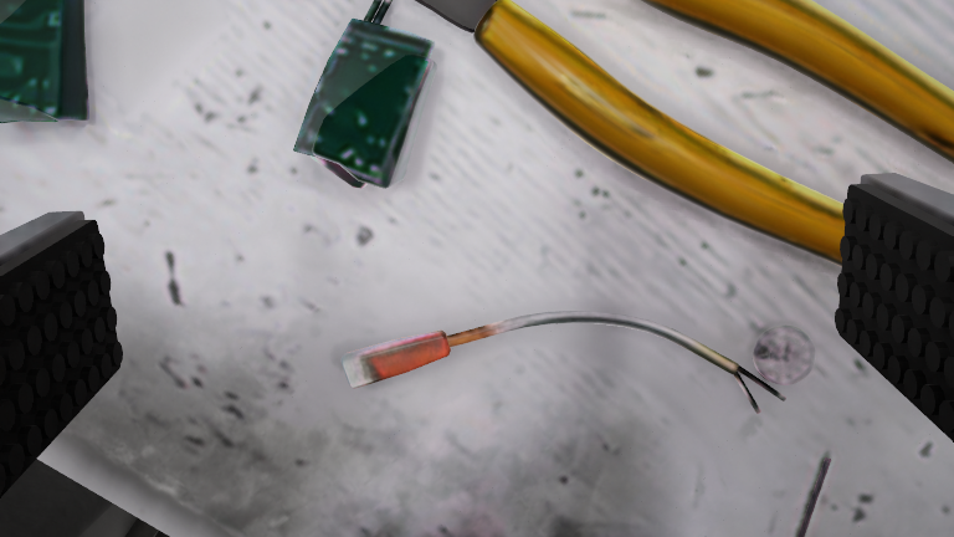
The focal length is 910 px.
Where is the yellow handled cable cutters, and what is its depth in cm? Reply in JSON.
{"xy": [663, 137], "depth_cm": 19.4}
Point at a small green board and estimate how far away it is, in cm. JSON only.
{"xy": [339, 129], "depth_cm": 18.9}
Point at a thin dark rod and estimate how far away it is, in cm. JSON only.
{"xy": [804, 526], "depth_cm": 21.8}
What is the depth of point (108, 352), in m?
0.116
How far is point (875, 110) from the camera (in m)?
0.196
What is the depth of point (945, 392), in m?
0.093
